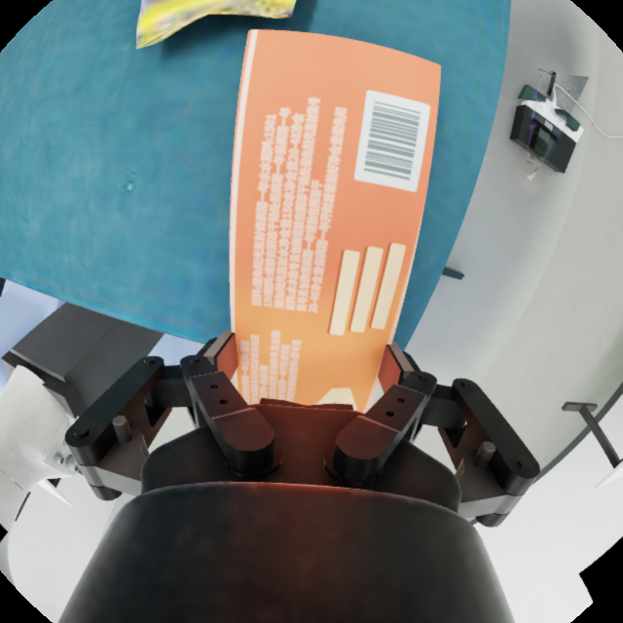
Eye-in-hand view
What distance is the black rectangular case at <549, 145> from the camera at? It's 65.3 centimeters away.
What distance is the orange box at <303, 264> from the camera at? It's 12.3 centimeters away.
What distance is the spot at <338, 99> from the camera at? It's 8.8 centimeters away.
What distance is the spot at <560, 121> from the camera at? It's 60.2 centimeters away.
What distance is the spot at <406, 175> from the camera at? It's 10.2 centimeters away.
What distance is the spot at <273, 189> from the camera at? It's 10.8 centimeters away.
